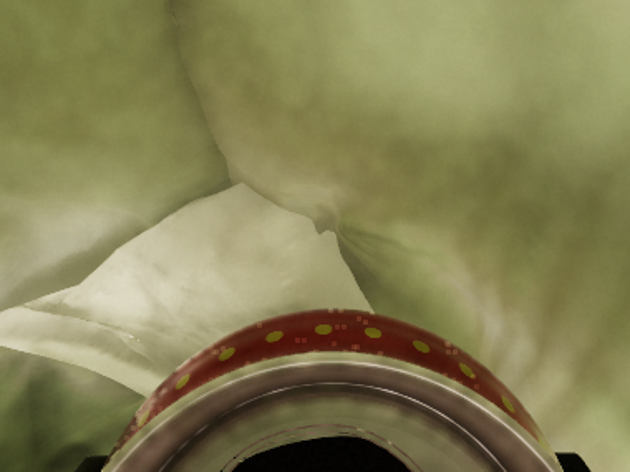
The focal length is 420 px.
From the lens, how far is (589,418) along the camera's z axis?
8.6 cm

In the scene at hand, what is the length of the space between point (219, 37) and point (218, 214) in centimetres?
7.3

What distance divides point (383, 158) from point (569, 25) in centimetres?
5.2

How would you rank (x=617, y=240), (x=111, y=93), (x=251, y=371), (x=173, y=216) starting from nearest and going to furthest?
(x=251, y=371), (x=617, y=240), (x=111, y=93), (x=173, y=216)

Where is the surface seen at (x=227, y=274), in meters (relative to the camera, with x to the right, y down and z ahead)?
(-0.033, 0.015, 0.162)

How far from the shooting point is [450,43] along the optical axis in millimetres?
62

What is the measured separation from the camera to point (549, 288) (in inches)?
3.43

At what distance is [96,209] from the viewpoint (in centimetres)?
14.9

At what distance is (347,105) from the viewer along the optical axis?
0.281 ft

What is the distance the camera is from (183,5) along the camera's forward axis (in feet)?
0.31

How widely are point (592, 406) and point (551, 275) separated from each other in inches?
1.14

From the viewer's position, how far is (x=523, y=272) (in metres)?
0.09

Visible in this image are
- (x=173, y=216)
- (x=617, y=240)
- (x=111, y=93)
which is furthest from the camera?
(x=173, y=216)

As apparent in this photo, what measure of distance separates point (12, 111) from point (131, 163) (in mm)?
37

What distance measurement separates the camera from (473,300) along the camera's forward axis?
135 mm

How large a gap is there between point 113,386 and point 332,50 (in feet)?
0.57

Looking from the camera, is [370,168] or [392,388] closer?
[392,388]

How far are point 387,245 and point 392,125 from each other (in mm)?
75

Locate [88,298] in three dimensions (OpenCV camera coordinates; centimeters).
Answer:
(-7.9, 2.2, 15.0)

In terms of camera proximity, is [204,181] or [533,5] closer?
[533,5]

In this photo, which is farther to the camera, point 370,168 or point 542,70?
point 370,168

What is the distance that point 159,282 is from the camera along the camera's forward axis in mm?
156

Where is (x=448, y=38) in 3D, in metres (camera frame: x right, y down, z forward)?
(0.019, -0.028, 0.062)
